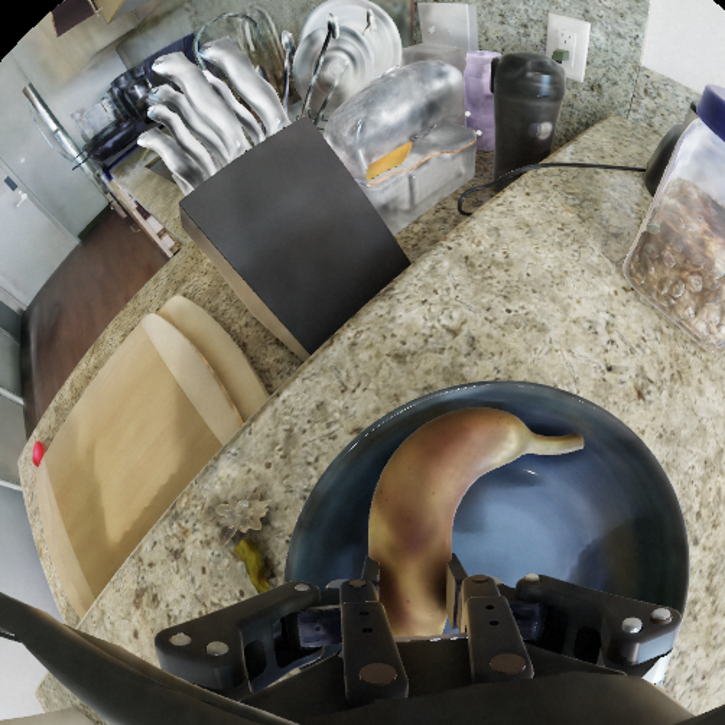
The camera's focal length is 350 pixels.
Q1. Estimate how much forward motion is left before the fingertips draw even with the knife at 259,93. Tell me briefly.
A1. 1.1 centimetres more.

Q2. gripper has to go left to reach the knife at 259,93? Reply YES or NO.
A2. YES.

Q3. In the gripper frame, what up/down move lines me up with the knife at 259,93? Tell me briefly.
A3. It's 34.0 centimetres up in the gripper's frame.

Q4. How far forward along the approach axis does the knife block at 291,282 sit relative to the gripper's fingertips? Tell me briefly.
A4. It's 9.7 centimetres.

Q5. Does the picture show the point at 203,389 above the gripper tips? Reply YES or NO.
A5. YES.

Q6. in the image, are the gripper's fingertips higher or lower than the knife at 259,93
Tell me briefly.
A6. In the image, the gripper's fingertips appear lower than the knife at 259,93.

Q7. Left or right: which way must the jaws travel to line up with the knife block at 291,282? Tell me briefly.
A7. Left, as far as I can tell.

